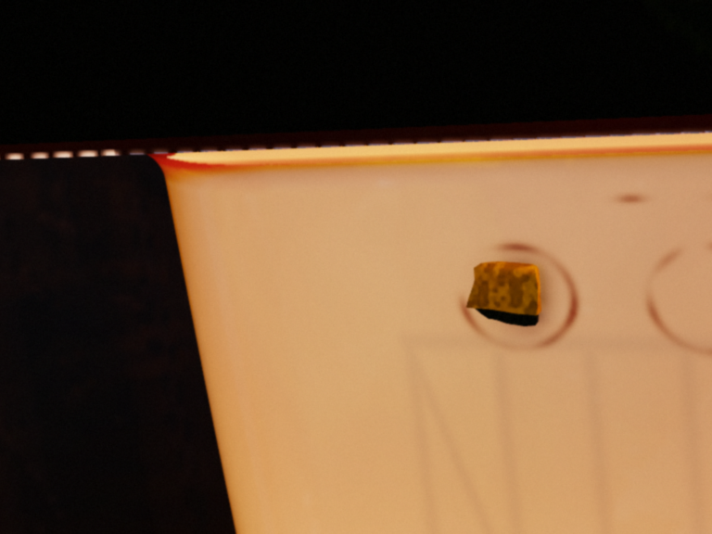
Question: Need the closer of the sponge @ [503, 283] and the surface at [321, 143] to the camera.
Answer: the surface at [321, 143]

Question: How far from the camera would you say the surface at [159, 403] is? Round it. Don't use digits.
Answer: ninety-one centimetres

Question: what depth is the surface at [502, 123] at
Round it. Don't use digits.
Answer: fifteen centimetres

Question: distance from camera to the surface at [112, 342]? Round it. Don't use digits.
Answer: ninety-two centimetres

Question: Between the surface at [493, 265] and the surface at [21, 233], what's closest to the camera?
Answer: the surface at [493, 265]

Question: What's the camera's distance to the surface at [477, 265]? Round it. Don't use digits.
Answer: thirty-four centimetres

